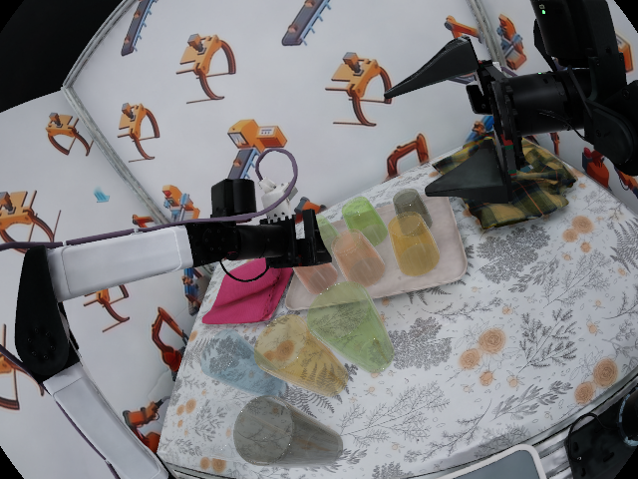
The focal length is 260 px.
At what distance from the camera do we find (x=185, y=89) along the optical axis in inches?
23.40

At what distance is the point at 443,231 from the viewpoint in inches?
19.09

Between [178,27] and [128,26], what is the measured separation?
19.2cm

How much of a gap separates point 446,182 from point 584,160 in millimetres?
554

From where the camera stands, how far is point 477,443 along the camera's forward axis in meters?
0.202

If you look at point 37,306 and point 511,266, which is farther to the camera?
point 511,266

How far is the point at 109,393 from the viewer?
41.9 cm

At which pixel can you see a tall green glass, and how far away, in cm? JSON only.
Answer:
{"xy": [370, 350], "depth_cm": 29.9}

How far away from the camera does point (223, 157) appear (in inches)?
28.64

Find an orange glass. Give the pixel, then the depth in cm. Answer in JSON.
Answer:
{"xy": [359, 254], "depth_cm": 45.2}

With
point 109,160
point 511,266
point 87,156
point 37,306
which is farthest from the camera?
point 109,160

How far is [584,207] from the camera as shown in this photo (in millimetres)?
309

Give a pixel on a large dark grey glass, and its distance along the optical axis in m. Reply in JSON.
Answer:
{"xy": [261, 429], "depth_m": 0.261}

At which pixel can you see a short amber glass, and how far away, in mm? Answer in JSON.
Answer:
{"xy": [415, 240], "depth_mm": 402}

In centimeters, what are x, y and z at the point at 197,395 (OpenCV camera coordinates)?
(-27.9, 35.9, 48.4)

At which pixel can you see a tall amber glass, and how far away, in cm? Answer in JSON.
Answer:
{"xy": [302, 367], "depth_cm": 28.4}

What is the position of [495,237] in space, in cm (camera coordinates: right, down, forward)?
(32.3, -0.5, 40.3)

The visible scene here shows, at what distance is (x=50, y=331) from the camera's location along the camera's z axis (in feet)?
0.467

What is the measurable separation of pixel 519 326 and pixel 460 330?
92 mm

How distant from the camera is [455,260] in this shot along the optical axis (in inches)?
16.50

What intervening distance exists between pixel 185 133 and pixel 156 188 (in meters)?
0.240

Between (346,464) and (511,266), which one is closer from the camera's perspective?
(346,464)
